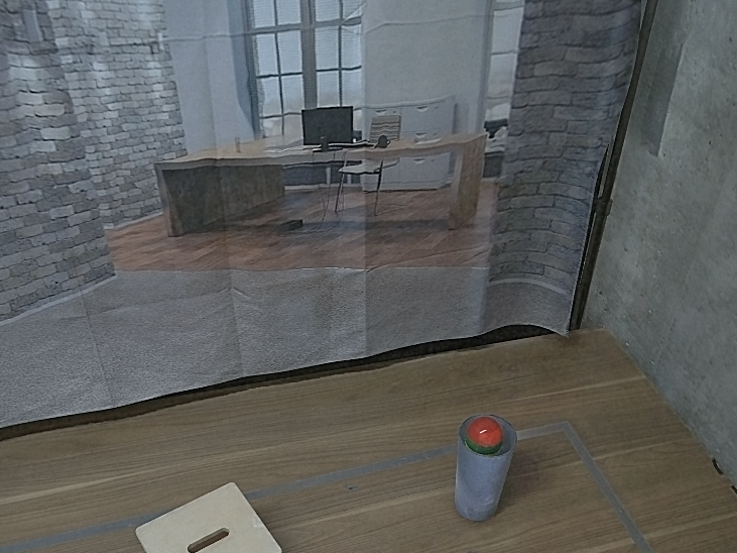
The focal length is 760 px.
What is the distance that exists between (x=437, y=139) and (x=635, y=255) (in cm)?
54.5

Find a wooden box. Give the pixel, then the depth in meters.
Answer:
(252,551), 1.041 meters

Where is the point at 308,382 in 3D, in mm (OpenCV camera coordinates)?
(-115, 205, 1474)

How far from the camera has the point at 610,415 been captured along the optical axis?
141.9 cm

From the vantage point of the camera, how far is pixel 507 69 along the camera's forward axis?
3.907 feet

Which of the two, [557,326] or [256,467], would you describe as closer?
[256,467]

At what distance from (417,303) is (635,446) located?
0.479 metres

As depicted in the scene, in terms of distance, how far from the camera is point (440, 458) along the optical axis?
1325mm

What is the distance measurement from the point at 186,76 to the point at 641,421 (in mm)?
996

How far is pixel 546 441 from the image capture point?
4.466 ft

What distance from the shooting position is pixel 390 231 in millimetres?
1298

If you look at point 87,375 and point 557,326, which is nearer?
point 87,375

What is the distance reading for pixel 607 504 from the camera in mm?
1248

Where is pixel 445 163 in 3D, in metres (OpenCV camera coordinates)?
(0.126, -0.183, 1.257)

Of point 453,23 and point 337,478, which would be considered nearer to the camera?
point 453,23

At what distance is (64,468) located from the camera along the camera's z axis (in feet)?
4.250

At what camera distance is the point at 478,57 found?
116.8cm

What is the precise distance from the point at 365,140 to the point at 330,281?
264 mm
